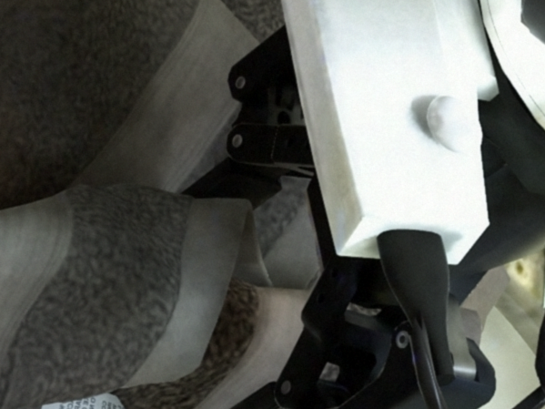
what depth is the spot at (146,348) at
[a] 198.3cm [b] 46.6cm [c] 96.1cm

c

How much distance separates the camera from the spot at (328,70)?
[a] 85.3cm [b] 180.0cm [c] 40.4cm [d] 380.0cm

a

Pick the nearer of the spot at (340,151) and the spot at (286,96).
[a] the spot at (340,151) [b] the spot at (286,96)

a

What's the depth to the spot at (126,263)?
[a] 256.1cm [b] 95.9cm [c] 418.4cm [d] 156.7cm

b

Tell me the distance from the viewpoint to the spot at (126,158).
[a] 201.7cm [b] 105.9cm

b

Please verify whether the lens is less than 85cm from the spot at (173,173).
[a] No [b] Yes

a

